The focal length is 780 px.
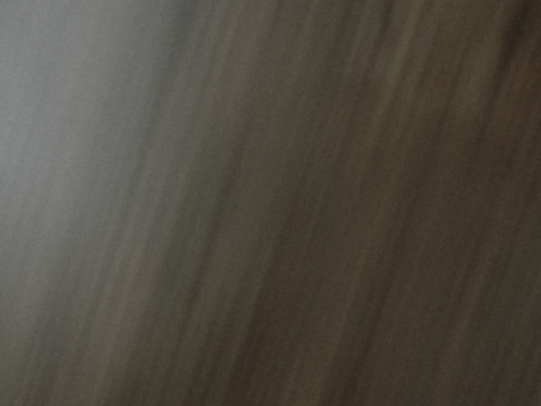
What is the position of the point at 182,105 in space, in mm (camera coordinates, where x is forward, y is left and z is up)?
(302, 34, 37)

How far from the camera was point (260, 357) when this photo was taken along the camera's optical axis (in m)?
0.302

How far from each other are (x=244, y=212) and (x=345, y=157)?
1.72 inches

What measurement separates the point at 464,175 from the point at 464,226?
0.019m

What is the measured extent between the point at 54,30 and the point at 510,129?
7.01 inches

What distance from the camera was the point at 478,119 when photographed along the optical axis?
0.296 metres

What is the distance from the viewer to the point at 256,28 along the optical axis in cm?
30.0

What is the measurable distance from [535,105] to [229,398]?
0.161m

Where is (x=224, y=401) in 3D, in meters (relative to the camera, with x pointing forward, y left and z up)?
(0.304, 0.018, -0.078)

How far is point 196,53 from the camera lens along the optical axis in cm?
30.1

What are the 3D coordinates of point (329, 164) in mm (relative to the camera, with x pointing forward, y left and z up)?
(299, -23, 15)

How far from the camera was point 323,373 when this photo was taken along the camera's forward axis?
0.301 metres

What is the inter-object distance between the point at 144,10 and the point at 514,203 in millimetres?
158

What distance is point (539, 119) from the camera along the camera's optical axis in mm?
295

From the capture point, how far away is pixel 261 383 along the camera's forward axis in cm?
30.3

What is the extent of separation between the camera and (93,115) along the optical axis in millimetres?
304

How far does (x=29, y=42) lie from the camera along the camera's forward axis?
304 mm
